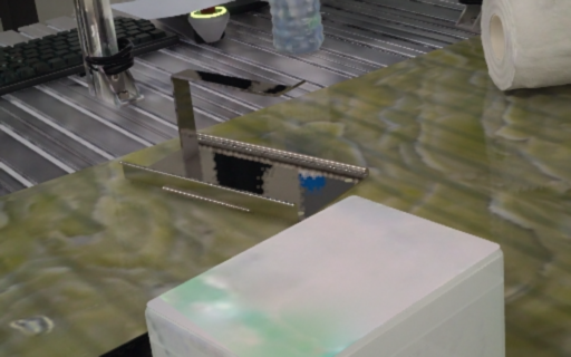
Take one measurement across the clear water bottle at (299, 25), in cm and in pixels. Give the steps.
Real size ≈ 5.7 cm
Endpoints: (272, 28), (322, 23)
Apparent size = √((322 - 272)² + (28 - 23)²) = 50 px
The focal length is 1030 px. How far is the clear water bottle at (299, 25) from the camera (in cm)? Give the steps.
Depth = focal length · real size / apparent size = 1030 · 5.7 / 50 = 117.4 cm
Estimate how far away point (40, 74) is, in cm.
115.3
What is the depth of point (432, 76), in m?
1.049
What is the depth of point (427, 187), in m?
0.812
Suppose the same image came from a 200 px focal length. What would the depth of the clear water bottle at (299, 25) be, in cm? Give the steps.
Depth = focal length · real size / apparent size = 200 · 5.7 / 50 = 22.8 cm
